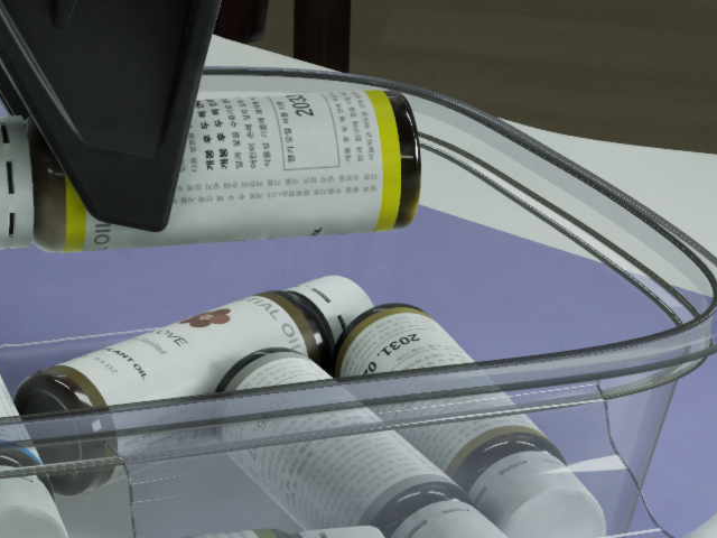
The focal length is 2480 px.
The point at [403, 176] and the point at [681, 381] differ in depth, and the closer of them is the point at [403, 176].
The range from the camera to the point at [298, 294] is 19.3 inches.
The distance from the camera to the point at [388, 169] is 16.0 inches.
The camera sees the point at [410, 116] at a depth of 16.2 inches.
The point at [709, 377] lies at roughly 20.5 inches from the camera.
